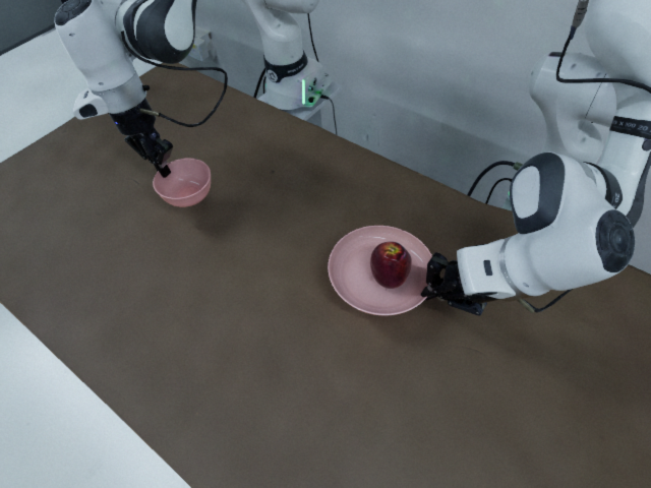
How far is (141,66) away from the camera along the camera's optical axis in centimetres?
146.3

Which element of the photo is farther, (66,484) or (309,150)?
(309,150)

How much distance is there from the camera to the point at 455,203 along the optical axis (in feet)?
3.493

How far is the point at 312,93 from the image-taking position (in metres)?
1.483

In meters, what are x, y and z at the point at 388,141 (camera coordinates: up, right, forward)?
(0.438, 0.268, 2.059)

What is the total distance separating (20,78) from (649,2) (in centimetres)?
159.8

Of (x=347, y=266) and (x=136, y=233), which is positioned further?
(x=136, y=233)

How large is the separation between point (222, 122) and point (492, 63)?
0.872m

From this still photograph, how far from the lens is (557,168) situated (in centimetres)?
59.4

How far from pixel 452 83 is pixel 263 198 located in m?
0.921

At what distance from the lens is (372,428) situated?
78.2 centimetres

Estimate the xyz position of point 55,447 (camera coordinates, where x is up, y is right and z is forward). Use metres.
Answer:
(-0.336, -0.444, 0.792)

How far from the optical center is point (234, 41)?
2259 millimetres

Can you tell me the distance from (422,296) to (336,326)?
171 millimetres

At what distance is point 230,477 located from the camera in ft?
2.447

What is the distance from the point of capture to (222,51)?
7.785ft
